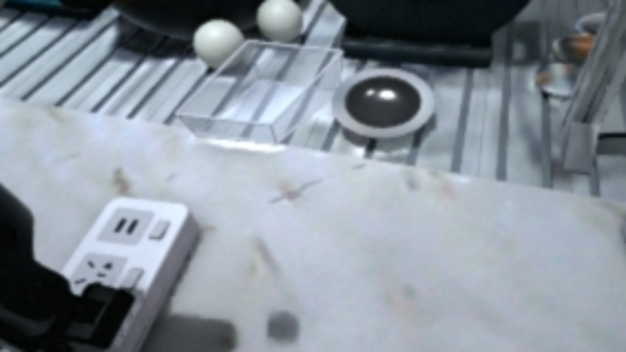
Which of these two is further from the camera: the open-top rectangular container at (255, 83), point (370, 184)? The open-top rectangular container at (255, 83) sits farther back.
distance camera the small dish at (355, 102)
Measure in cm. Around 47.6 centimetres.
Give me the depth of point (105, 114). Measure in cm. 53.3 centimetres from the camera.
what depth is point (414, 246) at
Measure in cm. Close to 36.8 centimetres.
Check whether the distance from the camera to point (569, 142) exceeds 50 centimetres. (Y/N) N
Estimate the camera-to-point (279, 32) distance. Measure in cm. Looks like 54.7 centimetres.
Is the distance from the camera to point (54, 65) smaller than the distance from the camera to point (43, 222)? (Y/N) N
